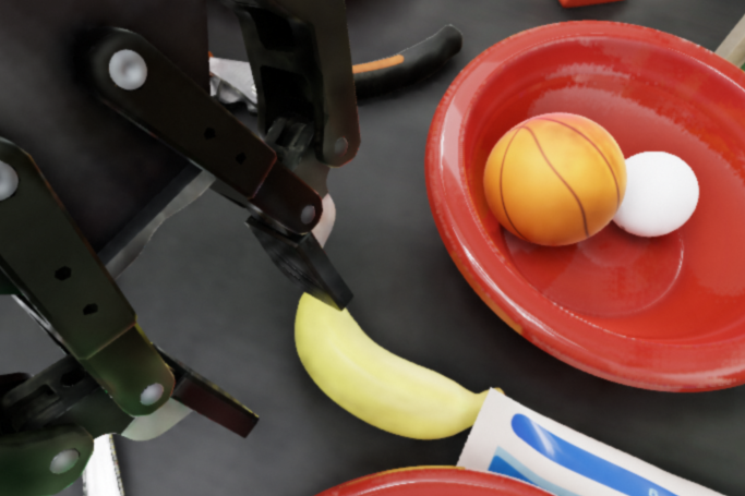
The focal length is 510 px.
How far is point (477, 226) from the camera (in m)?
0.194
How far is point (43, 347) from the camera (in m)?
0.214
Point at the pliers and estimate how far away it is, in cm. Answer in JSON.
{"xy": [364, 77], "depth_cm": 26.9}
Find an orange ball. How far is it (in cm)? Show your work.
Pixel: (531, 198)
Opposite edges: (483, 179), (627, 179)
Size in the image = 627 - 483 = 144 px
Physical size ~ 5.9 cm
Depth = focal length * physical size / size in the image = 510 * 5.9 / 144 = 20.9 cm
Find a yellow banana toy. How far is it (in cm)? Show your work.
Pixel: (353, 366)
Opposite edges: (294, 330), (467, 428)
Size in the image = sqrt((467 - 294)**2 + (428 - 330)**2) = 199 px
Physical size ~ 7.7 cm
Depth = focal length * physical size / size in the image = 510 * 7.7 / 199 = 19.7 cm
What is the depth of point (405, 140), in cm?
27.4
